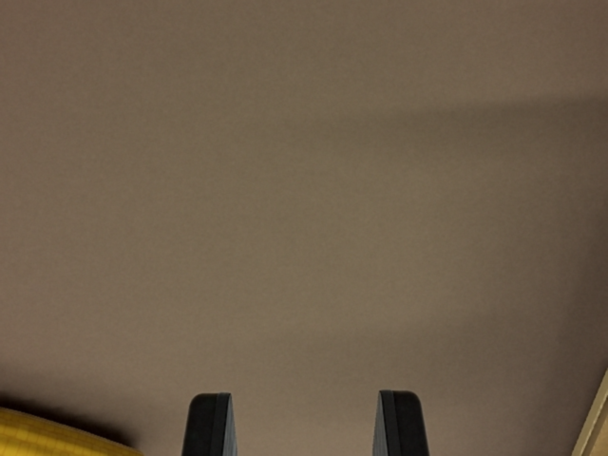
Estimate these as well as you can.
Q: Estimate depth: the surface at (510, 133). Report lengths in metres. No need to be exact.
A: 0.29
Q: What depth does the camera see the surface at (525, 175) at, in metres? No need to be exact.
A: 0.30
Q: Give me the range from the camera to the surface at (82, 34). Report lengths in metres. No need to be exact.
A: 0.24
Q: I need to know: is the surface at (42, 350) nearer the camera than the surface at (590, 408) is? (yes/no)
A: Yes.
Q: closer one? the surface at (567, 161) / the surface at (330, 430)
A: surface at (567, 161)
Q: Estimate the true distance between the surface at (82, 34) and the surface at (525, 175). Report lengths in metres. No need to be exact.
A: 0.20
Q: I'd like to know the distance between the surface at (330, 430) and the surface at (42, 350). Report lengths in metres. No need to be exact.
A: 0.17
